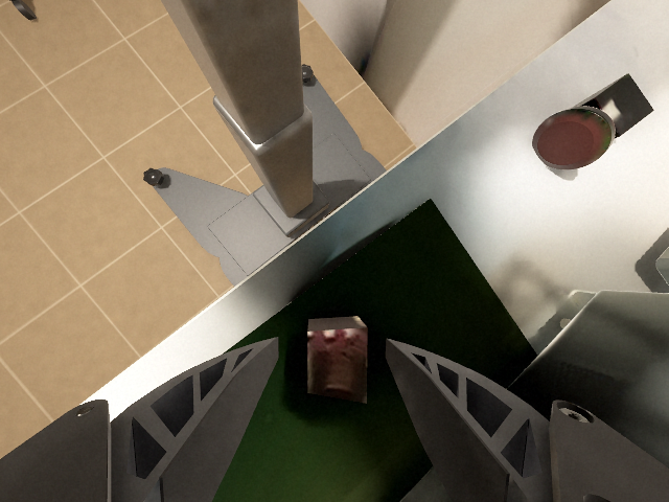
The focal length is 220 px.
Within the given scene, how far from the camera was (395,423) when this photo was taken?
0.133m

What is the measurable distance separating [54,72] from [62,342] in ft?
3.592

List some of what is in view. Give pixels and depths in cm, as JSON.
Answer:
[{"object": "small block", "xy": [331, 363], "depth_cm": 10.7}]

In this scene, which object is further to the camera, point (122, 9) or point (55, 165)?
point (122, 9)

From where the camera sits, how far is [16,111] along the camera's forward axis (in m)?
0.880

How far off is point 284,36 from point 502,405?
12.44 inches

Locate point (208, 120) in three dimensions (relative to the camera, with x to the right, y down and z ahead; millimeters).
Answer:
(-547, -565, 951)

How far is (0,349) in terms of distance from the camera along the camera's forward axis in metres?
0.827

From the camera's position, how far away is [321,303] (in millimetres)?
133

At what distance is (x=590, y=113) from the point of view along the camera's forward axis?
123mm

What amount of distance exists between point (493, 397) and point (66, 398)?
1.423 metres

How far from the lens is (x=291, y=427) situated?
5.00 inches

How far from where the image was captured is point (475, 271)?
14.3 centimetres

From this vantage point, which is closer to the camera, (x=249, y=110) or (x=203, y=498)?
(x=203, y=498)

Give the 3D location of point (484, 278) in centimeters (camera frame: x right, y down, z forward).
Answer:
(9.9, 1.8, 14.4)

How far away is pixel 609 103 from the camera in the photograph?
0.428 feet

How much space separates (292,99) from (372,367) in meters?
0.336

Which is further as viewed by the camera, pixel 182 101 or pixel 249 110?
pixel 182 101
